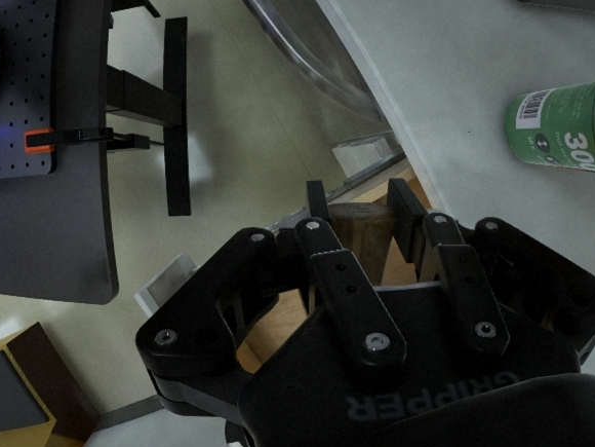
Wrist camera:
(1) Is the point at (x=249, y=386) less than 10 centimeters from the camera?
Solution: yes
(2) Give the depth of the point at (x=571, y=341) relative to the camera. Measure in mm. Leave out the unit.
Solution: 80
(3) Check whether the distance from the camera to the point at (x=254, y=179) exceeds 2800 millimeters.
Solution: no
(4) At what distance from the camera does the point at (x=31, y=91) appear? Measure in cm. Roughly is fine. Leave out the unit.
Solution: 33
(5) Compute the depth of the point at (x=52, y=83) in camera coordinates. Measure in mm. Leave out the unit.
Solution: 338
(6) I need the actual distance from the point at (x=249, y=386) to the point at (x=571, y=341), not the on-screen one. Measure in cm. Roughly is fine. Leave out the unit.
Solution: 9
